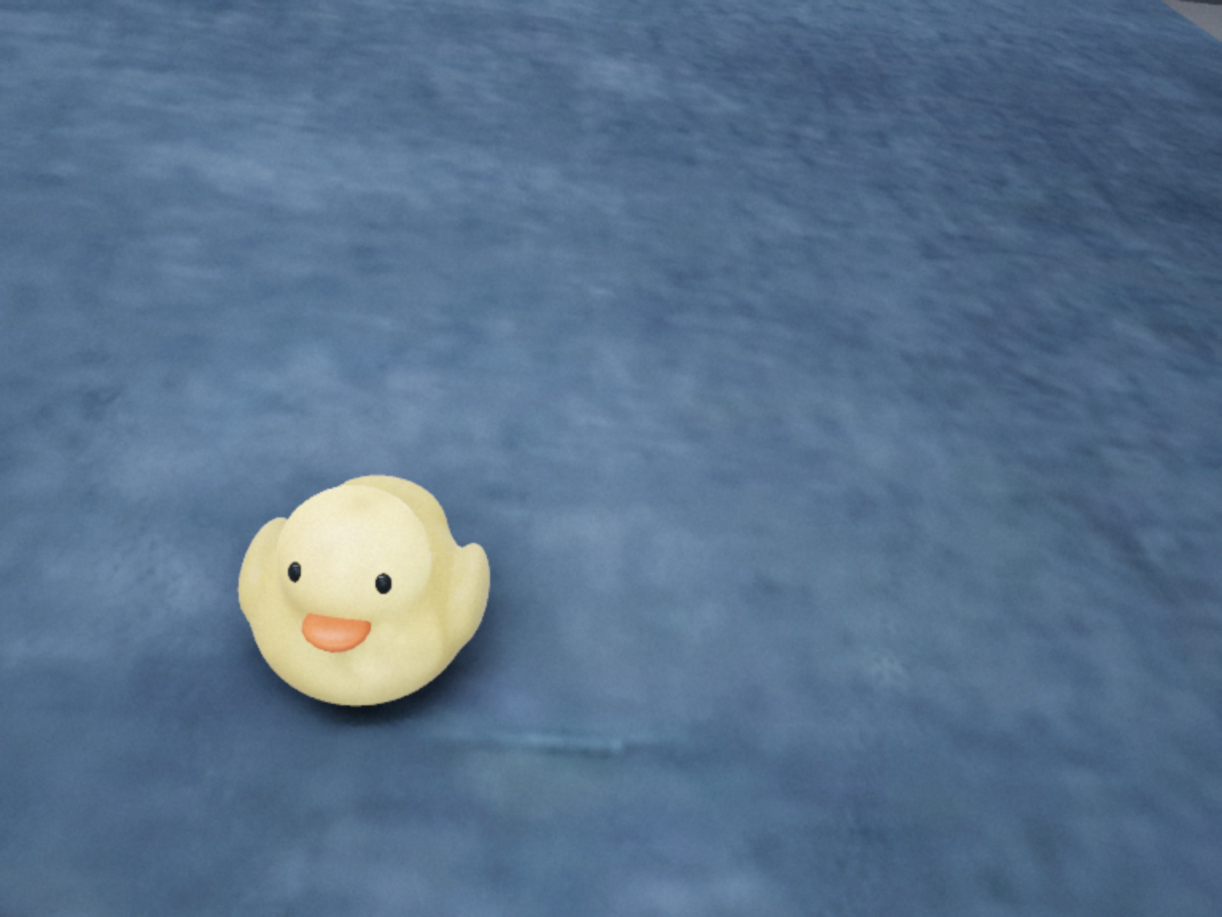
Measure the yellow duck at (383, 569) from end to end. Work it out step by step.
Actual size ≈ 3.5 cm
Edges: (275, 671), (443, 514)
Apparent size = √((443 - 275)² + (671 - 514)²) = 230 px
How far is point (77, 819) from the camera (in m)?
0.136
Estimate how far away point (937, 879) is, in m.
0.146
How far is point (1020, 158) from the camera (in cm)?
36.2
